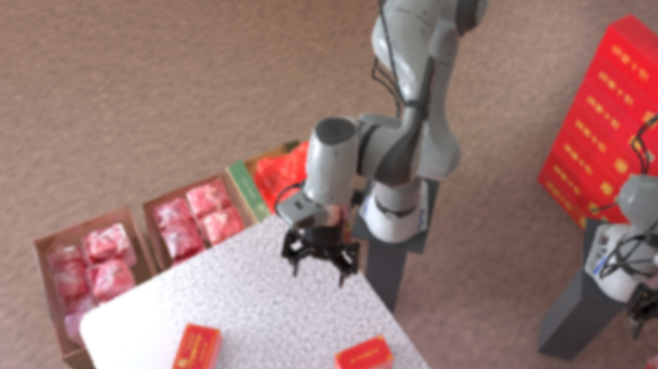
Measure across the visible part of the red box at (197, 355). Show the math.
Physical span ≈ 9.1 cm
Edge pixels: (178, 349), (216, 361)
Span in pixels = √((216 − 178)² + (361 − 349)²) = 40 px
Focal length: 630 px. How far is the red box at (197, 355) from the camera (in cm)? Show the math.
Depth = focal length × physical span / span in pixels = 630 × 9.1 / 40 = 143.3 cm
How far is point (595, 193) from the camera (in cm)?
224.8
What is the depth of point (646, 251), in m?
1.436
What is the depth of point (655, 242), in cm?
112.0
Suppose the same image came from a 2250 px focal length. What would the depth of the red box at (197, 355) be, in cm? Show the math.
Depth = focal length × physical span / span in pixels = 2250 × 9.1 / 40 = 511.9 cm
